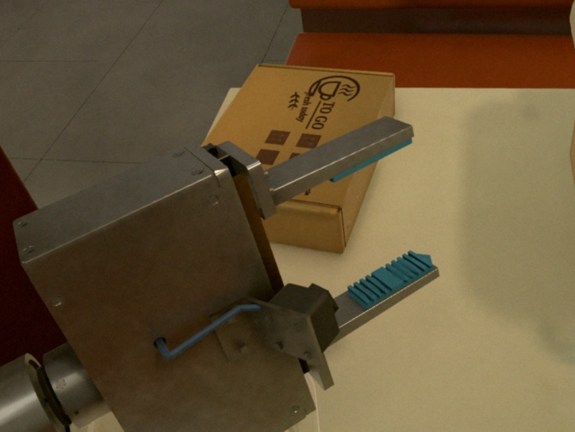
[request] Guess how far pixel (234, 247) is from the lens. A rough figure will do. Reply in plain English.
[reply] It's roughly 0.25 m from the lens.
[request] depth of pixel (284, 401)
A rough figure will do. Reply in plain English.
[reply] It's about 0.29 m away.
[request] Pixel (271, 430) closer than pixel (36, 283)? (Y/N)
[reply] N.
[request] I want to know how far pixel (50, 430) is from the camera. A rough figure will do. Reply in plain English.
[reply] About 0.24 m.
